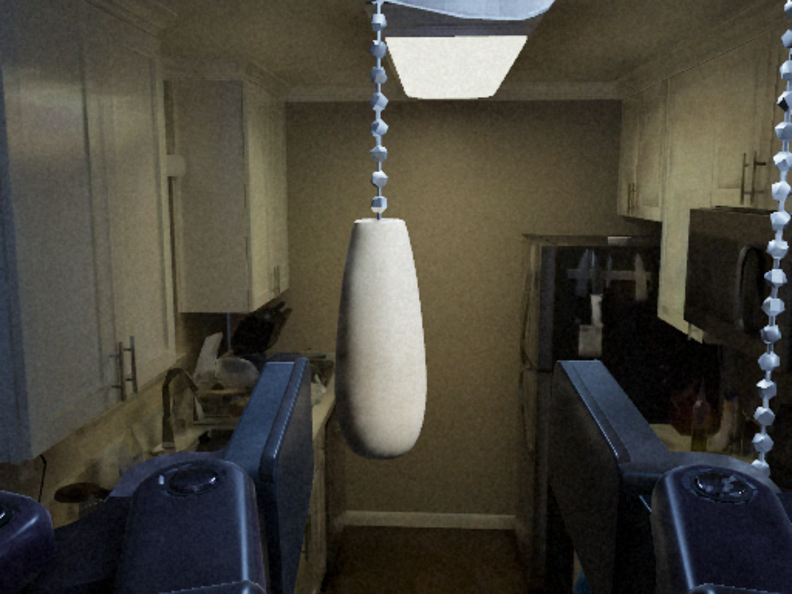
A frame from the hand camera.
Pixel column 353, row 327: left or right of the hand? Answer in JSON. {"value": "left"}
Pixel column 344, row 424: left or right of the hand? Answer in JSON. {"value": "left"}
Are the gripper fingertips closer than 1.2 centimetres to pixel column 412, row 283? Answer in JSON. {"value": false}
